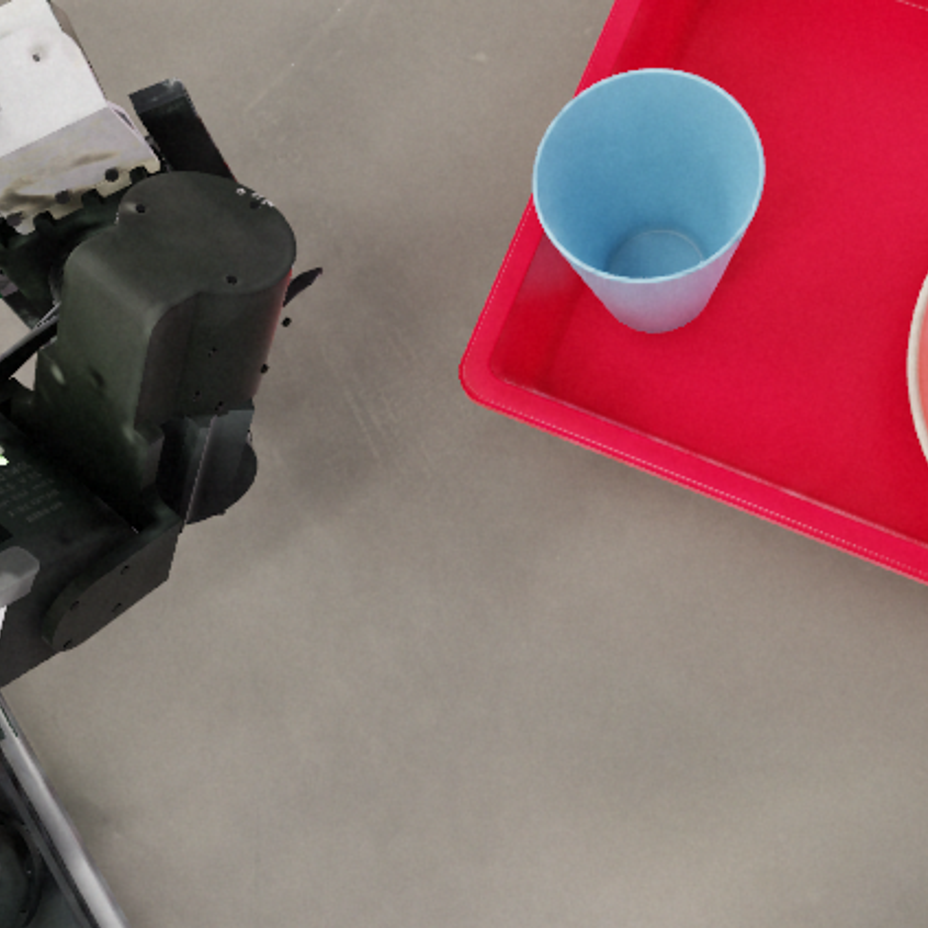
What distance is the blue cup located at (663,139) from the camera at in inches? 23.6
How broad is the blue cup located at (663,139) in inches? 3.5
